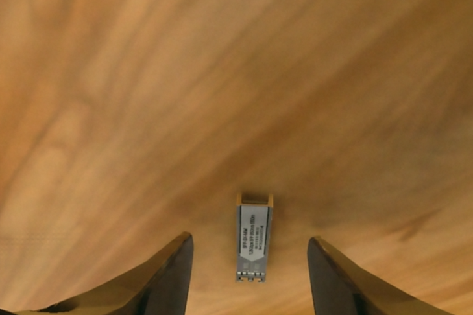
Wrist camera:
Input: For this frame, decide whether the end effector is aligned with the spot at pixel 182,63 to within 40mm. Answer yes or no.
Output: no
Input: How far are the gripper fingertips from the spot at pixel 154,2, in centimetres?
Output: roughly 8.4cm
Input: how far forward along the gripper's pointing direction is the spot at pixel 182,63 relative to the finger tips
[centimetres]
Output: 1.0cm ahead.
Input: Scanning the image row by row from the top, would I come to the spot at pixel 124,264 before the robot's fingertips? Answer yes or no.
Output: No.
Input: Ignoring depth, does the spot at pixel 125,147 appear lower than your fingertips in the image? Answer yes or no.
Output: No.
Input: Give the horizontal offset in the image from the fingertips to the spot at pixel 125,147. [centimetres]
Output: Maybe 4.3cm left.
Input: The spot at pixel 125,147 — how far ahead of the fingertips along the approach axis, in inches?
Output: Approx. 0.4in.
